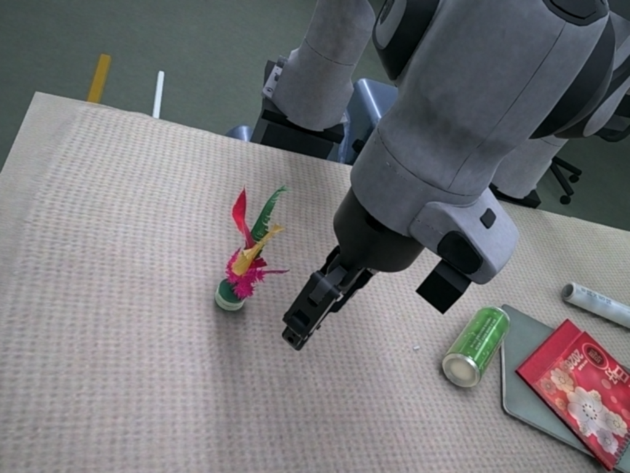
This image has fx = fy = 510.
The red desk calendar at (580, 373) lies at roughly 0.801 m from the camera.
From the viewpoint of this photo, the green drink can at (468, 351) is 0.692 m away.
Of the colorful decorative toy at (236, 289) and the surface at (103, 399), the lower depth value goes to the surface at (103, 399).
